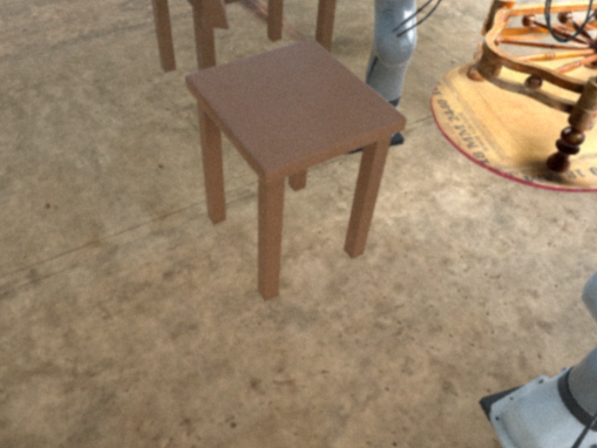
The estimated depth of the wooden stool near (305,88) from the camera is 1.08 m.
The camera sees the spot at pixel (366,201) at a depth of 1.19 m.
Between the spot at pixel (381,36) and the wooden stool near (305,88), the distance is 0.38 m.
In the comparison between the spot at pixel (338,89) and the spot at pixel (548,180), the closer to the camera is the spot at pixel (338,89).
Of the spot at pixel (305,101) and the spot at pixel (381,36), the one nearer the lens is the spot at pixel (305,101).
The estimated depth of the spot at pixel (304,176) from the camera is 1.47 m.
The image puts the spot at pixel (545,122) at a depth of 1.73 m.
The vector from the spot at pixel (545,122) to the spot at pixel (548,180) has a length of 0.28 m.
